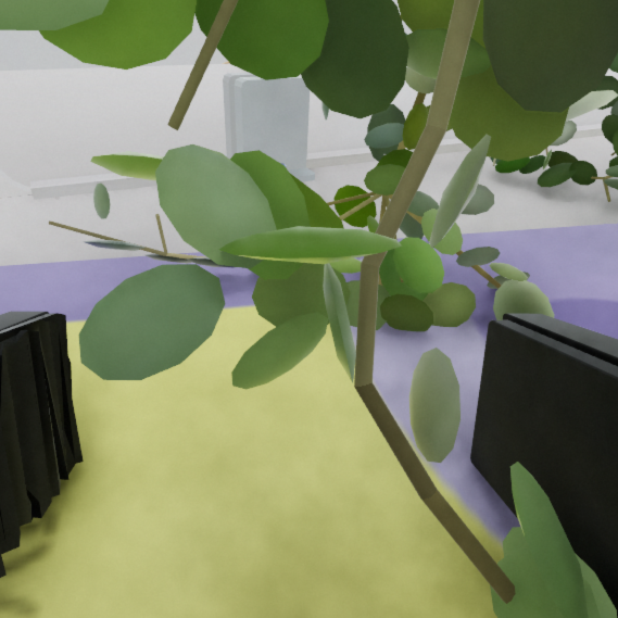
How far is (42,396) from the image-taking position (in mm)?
66

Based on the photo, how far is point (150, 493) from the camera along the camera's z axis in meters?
0.08

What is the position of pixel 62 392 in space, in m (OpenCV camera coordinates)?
(-0.042, 0.014, 0.074)

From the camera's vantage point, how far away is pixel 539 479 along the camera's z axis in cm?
6.4

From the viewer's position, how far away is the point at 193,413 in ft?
0.31

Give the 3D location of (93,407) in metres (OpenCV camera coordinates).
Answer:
(-0.046, 0.021, 0.093)

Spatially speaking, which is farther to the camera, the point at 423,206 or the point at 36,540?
the point at 423,206

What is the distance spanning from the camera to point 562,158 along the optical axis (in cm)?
25.5

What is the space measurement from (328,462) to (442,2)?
70 mm

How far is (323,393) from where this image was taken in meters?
0.10

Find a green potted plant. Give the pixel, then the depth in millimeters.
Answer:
[509, 37], 40 millimeters

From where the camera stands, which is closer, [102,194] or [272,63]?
[272,63]

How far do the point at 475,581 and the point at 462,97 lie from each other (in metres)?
0.07

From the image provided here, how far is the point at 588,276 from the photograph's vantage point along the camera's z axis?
15.6 centimetres

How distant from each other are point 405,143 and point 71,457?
0.355 ft

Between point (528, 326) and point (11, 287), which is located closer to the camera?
point (528, 326)

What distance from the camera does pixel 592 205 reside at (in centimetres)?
23.1

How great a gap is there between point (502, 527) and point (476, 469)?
0.039 feet
